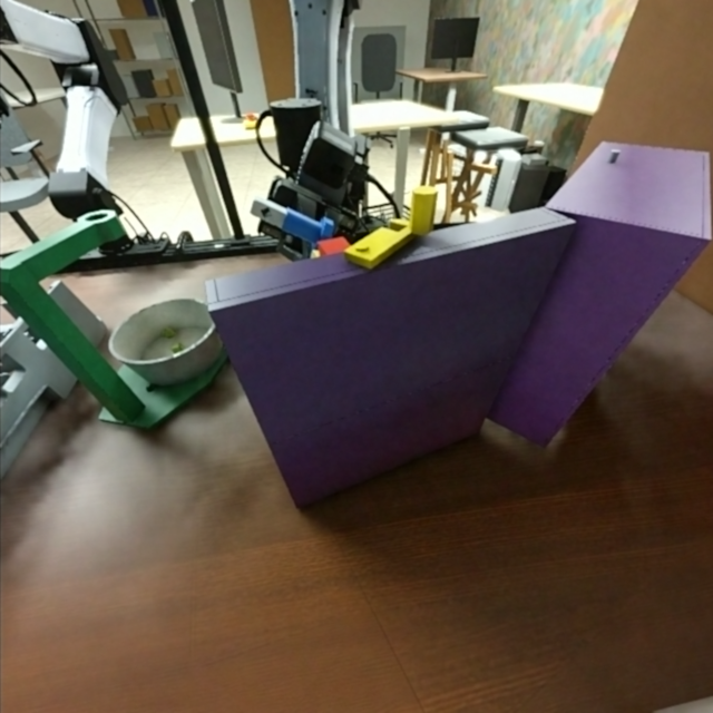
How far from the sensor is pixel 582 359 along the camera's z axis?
0.263 metres

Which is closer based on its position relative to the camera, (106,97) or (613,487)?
(613,487)

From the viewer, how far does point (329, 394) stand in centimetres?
21.7

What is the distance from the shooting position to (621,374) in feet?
1.424

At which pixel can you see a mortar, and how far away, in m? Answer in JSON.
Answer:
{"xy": [135, 350], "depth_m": 0.456}

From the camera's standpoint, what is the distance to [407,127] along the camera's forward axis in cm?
152.5

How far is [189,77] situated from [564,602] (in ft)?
2.731

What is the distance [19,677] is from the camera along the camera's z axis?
0.787 feet

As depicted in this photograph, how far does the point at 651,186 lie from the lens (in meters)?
0.240

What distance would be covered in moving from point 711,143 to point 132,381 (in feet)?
3.075

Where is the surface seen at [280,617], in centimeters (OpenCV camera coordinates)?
(-6.3, 21.6, 26.1)

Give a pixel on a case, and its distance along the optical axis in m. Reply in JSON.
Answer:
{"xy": [310, 352], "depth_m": 0.184}

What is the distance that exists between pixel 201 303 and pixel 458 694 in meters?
0.512

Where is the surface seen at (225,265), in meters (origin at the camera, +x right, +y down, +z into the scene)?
(-0.281, -0.195, 0.677)

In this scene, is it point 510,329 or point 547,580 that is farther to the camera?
point 547,580

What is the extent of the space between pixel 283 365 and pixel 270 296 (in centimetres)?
4.7

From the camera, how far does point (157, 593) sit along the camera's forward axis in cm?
27.5

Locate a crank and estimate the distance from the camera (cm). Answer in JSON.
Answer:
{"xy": [296, 225], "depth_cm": 26.5}

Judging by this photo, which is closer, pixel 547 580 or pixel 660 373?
pixel 547 580

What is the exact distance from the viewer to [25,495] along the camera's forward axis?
33.9 cm
